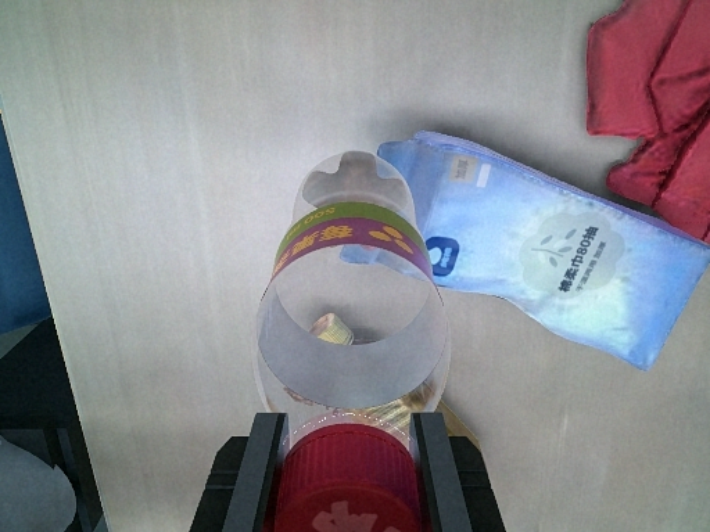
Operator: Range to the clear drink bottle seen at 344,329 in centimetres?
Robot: 13.7
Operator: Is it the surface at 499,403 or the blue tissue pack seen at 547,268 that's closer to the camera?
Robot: blue tissue pack seen at 547,268
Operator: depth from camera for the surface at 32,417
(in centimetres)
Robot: 53.4
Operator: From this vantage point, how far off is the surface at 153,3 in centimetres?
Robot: 39.5
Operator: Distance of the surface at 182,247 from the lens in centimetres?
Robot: 46.7
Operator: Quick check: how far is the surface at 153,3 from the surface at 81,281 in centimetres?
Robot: 23.8
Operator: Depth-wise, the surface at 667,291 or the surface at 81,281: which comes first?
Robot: surface at 667,291
